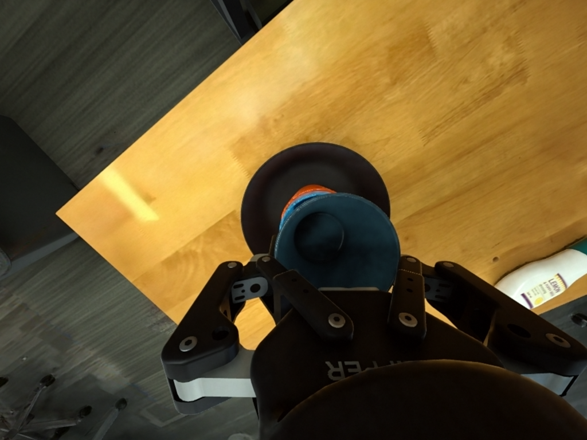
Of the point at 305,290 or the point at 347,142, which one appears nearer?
the point at 305,290

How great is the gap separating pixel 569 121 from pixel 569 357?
364mm

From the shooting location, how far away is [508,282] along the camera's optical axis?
305 millimetres

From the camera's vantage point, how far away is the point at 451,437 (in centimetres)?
2.7

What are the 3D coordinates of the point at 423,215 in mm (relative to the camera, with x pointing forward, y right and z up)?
(291, 192, 7)

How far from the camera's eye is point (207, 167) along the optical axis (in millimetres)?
273

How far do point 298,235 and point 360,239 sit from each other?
0.201ft

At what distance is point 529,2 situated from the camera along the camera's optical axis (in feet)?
0.704

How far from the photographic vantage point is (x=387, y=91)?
0.794 feet

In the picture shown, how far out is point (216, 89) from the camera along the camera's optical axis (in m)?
0.243

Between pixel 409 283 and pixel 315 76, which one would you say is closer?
pixel 409 283

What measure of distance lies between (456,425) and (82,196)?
424 mm

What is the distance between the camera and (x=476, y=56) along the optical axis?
23.0cm

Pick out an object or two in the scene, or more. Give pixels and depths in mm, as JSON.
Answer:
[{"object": "orange cup", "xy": [300, 193], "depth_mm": 194}]

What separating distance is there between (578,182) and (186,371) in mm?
490

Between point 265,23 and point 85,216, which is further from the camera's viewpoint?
point 265,23

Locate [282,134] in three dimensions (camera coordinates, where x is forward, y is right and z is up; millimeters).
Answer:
(259, -14, 112)

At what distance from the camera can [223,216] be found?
0.295m
